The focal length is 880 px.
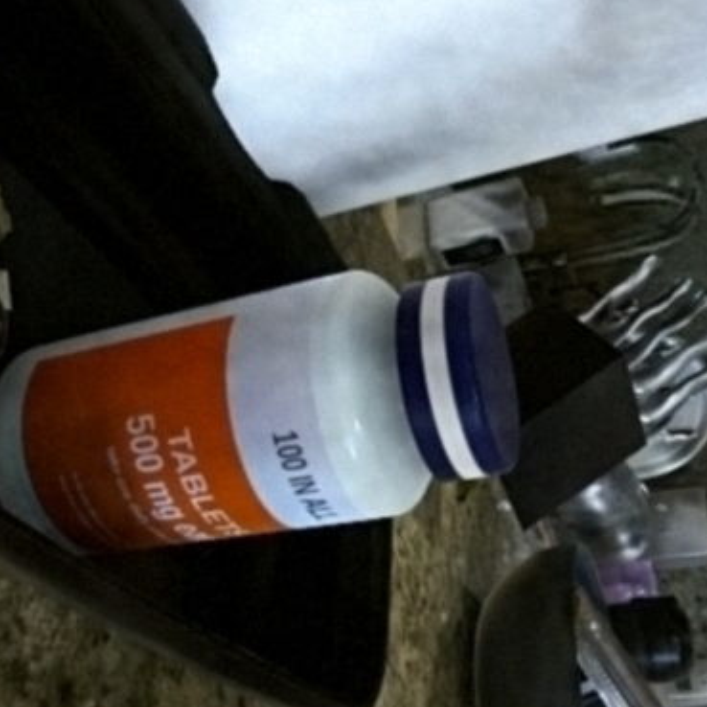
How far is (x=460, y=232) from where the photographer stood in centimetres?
107.8

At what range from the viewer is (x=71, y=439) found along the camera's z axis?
6.81 inches

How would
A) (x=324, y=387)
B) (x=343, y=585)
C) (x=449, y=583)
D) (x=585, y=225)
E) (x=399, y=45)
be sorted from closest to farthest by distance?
(x=324, y=387), (x=399, y=45), (x=343, y=585), (x=449, y=583), (x=585, y=225)

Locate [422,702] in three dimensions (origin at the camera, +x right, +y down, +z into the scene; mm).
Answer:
(34, 171, 422)

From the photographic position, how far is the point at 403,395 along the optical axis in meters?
0.155

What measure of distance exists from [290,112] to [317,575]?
14.4cm

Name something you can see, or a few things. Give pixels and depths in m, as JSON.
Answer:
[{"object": "knife", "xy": [677, 395], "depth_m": 0.830}]

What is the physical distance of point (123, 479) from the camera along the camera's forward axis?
6.71 inches

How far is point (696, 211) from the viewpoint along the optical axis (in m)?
1.728

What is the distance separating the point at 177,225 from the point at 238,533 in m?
0.123

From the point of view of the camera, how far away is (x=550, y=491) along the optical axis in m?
0.806

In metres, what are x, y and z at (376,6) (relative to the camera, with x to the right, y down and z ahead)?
(0.006, -0.085, 0.221)

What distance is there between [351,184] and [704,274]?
1477mm

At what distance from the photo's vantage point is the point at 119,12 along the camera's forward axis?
21.6 cm

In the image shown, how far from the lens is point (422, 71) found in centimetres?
23.2

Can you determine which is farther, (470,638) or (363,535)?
(470,638)

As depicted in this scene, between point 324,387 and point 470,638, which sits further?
point 470,638

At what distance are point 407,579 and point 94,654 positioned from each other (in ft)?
0.811
